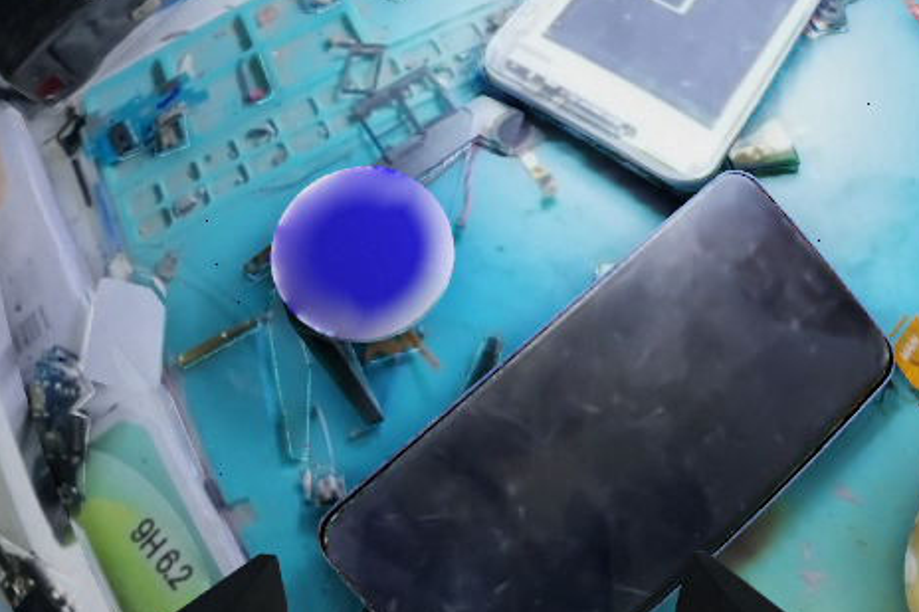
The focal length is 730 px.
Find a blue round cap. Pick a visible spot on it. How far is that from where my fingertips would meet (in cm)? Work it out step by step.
Where the fingertips would meet: pixel (480, 586), depth ≈ 11.4 cm
Blue round cap: pixel (359, 222), depth ≈ 19.0 cm
Ahead = object depth - fingertip depth = 19.0 - 11.4 = 7.6 cm
Right of the fingertips ≈ -3.1 cm
Down from the fingertips ≈ -7.6 cm
Distance = √(ahead² + right² + down²) = √(7.6² + (-3.1)² + (-7.6)²) = 11.2 cm
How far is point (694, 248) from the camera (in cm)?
19.0
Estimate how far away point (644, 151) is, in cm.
19.3
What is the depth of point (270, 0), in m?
0.222
